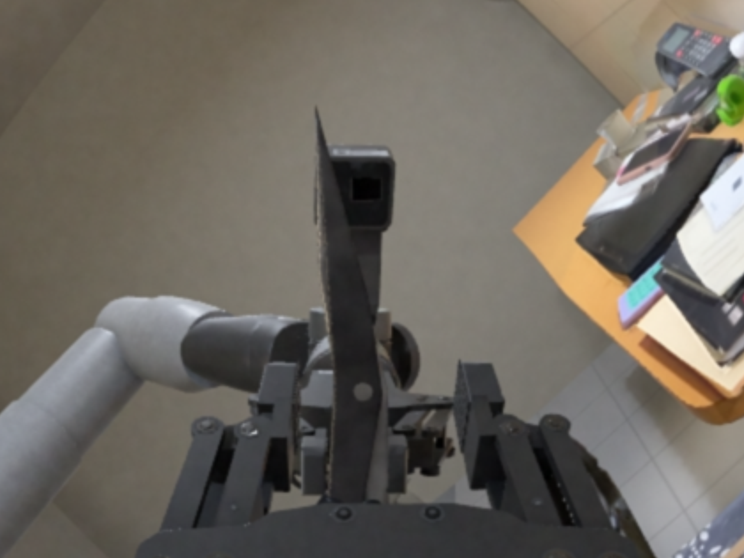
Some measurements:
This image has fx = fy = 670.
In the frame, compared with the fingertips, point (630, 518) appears lower.
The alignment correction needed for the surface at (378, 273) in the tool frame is 0.7 cm right and 7.5 cm down.
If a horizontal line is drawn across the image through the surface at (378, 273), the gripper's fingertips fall below it.
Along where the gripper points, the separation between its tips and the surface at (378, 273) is 19.9 cm.
